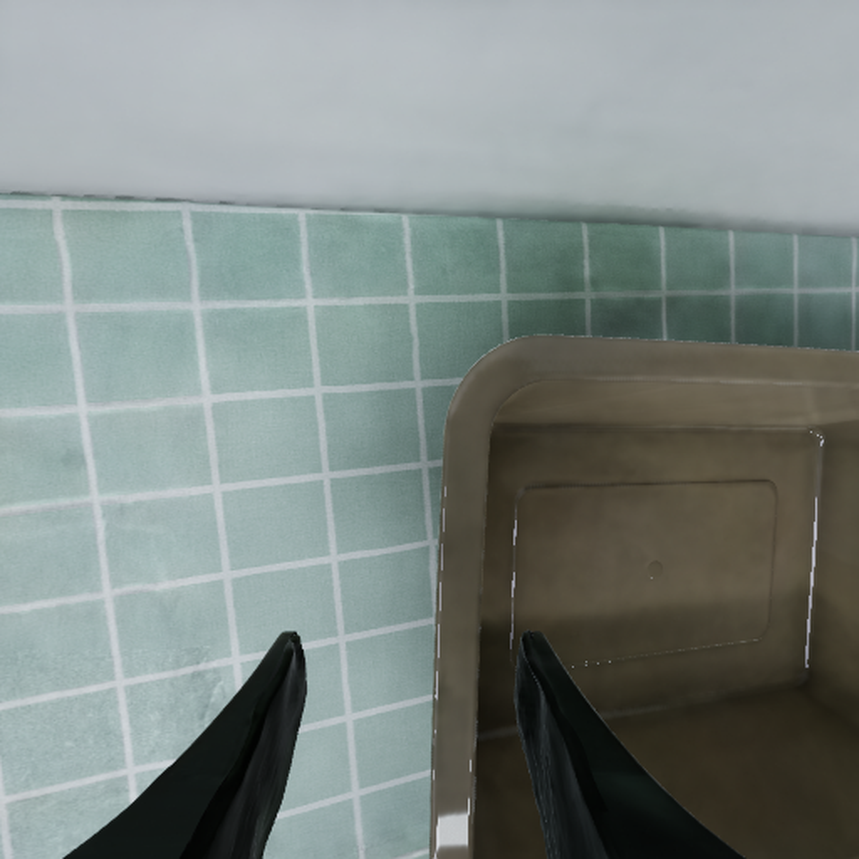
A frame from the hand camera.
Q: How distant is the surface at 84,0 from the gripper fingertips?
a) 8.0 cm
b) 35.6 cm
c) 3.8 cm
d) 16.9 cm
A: d)
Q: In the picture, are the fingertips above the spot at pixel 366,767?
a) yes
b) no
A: a)
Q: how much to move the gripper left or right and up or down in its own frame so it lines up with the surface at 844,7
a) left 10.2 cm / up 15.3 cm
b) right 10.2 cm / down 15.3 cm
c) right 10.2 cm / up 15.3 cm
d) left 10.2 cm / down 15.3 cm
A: c)
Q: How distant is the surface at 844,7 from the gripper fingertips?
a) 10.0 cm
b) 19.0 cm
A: b)
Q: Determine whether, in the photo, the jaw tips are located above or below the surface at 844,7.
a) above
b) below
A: b)
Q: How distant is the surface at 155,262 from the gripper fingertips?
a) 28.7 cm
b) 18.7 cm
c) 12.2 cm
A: b)
